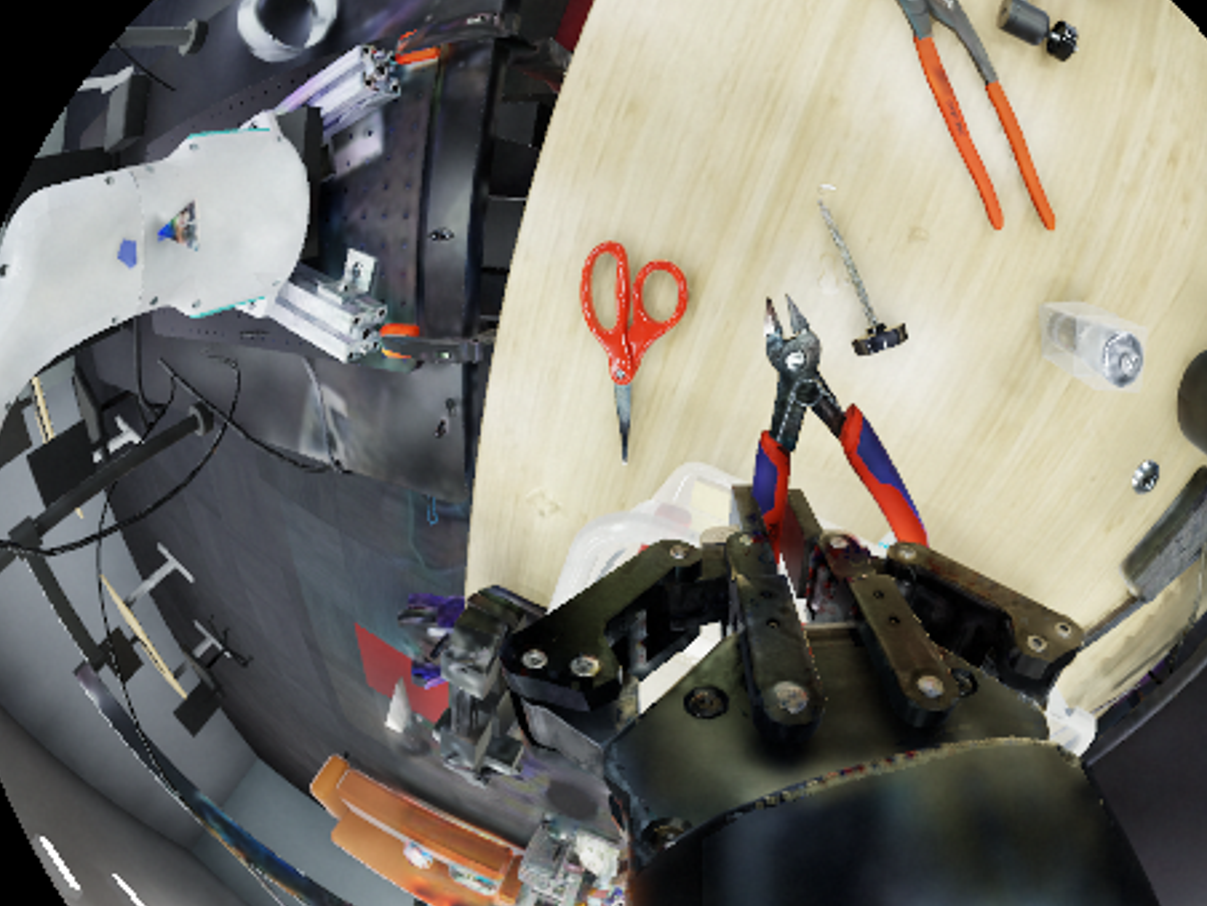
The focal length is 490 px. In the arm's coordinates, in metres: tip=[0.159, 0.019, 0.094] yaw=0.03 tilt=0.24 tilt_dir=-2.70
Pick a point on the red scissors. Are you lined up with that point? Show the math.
Red scissors: pixel (620, 356)
Where the gripper would land: (778, 377)
Offset right in the image: about -0.105 m
Offset up in the image: about 0.011 m
Image right, in the arm's axes = (cos(yaw), sin(yaw)) = (cos(0.03), sin(0.03)) = (1.000, 0.030)
Image up, in the arm's axes = (-sin(yaw), cos(yaw)) = (-0.030, 1.000)
Move = offset right * image right + offset up * image up = -0.105 * (1.000, 0.030) + 0.011 * (-0.030, 1.000) = (-0.105, 0.008) m
Goal = tip + move = (0.159, 0.019) + (-0.105, 0.008) = (0.054, 0.027) m
Length of the move = sqrt((-0.105)^2 + 0.008^2) = 0.105 m
Lined up (within 0.02 m)? 0.105 >= 0.02, so no
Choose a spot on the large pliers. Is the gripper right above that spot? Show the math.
Large pliers: pixel (917, 14)
Where the gripper would land: (778, 377)
Offset right in the image: about 0.081 m
Offset up in the image: about 0.254 m
Image right, in the arm's axes = (cos(yaw), sin(yaw)) = (cos(0.03), sin(0.03)) = (1.000, 0.030)
Image up, in the arm's axes = (-sin(yaw), cos(yaw)) = (-0.030, 1.000)
Move = offset right * image right + offset up * image up = 0.081 * (1.000, 0.030) + 0.254 * (-0.030, 1.000) = (0.073, 0.256) m
Goal = tip + move = (0.159, 0.019) + (0.073, 0.256) = (0.232, 0.275) m
Length of the move = sqrt(0.073^2 + 0.256^2) = 0.266 m
Lined up (within 0.02 m)? 0.266 >= 0.02, so no
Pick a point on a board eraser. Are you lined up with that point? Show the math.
Board eraser: pixel (1144, 573)
Where the gripper would land: (778, 377)
Offset right in the image: about 0.341 m
Offset up in the image: about -0.101 m
Image right, in the arm's axes = (cos(yaw), sin(yaw)) = (cos(0.03), sin(0.03)) = (1.000, 0.030)
Image up, in the arm's axes = (-sin(yaw), cos(yaw)) = (-0.030, 1.000)
Move = offset right * image right + offset up * image up = 0.341 * (1.000, 0.030) + (-0.101) * (-0.030, 1.000) = (0.344, -0.091) m
Goal = tip + move = (0.159, 0.019) + (0.344, -0.091) = (0.503, -0.072) m
Length of the move = sqrt(0.344^2 + (-0.091)^2) = 0.356 m
Lined up (within 0.02 m)? 0.356 >= 0.02, so no
